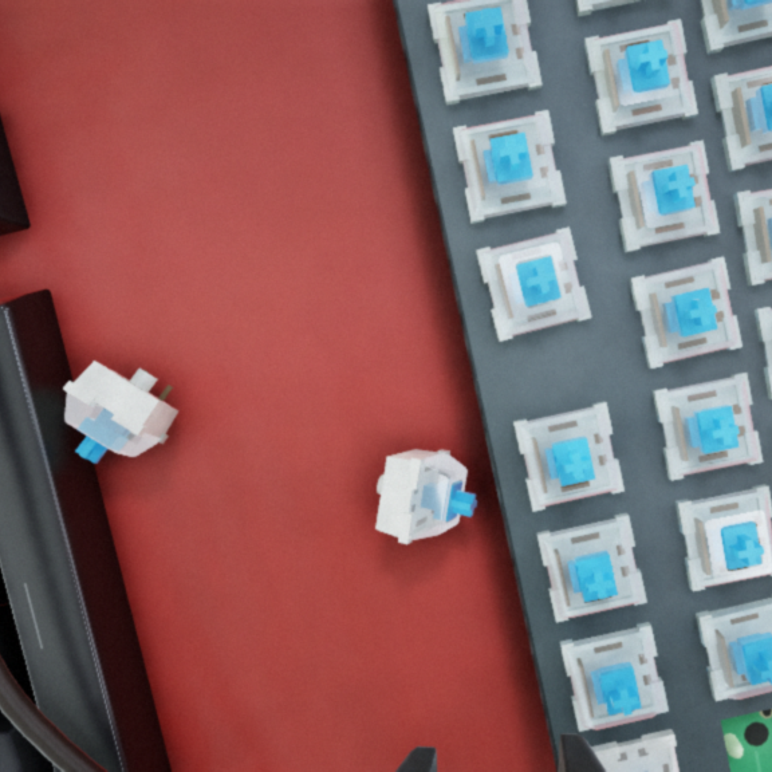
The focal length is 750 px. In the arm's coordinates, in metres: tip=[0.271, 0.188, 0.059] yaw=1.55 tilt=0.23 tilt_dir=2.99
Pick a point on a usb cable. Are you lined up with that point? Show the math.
Usb cable: at (3, 690)
Going straight down, the gripper lands at: (498, 645)
Offset right in the picture ~ -0.083 m
Offset up in the picture ~ -0.001 m
Picture right, in the arm's axes = (cos(yaw), sin(yaw)) = (cos(1.55), sin(1.55)) = (0.021, 1.000)
Picture up, in the arm's axes = (-sin(yaw), cos(yaw)) = (-1.000, 0.021)
Move = offset right * picture right + offset up * picture up = -0.083 * (0.021, 1.000) + (-0.001) * (-1.000, 0.021) = (-0.001, -0.083) m
New position = tip + move = (0.271, 0.188) + (-0.001, -0.083) = (0.270, 0.105) m
Distance to move = sqrt((-0.001)**2 + (-0.083)**2) = 0.083 m
Lined up (within 0.02 m)? 0.083 >= 0.02, so no
